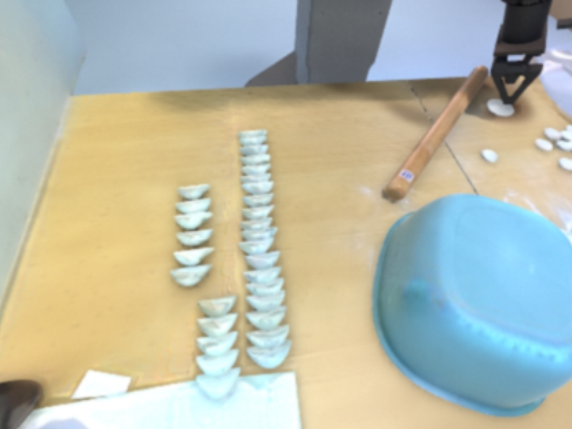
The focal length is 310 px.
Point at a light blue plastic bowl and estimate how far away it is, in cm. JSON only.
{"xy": [487, 263], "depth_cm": 28.5}
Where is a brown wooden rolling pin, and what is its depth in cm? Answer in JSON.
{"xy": [466, 94], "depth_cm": 55.1}
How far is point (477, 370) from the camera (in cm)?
26.6
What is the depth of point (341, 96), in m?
0.570
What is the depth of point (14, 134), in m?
0.378
